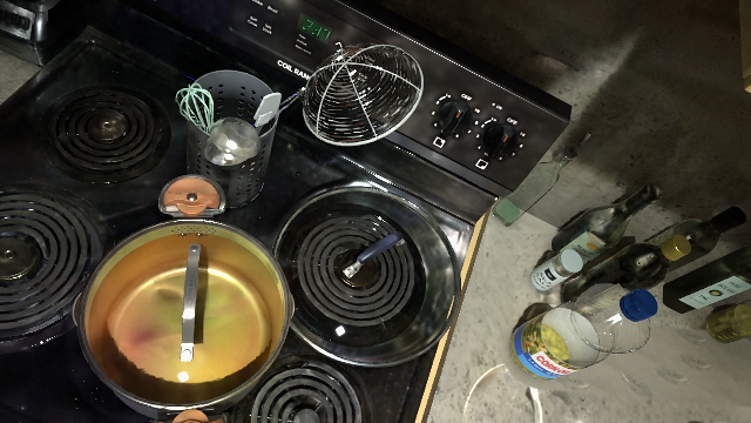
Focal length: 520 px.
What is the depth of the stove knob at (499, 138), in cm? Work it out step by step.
Actual span ≈ 4.9 cm
Edges: (484, 145), (517, 132)
Apparent span = √((517 − 484)² + (145 − 132)²) = 35 px
Depth = focal length × actual span / apparent span = 520 × 4.9 / 35 = 72.8 cm
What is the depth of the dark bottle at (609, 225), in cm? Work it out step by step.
Actual span ≈ 6.9 cm
Edges: (597, 206), (618, 240)
Apparent span = √((618 − 597)² + (240 − 206)²) = 40 px
Depth = focal length × actual span / apparent span = 520 × 6.9 / 40 = 89.7 cm
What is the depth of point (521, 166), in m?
0.77
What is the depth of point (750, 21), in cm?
43.2
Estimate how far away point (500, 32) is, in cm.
76.1
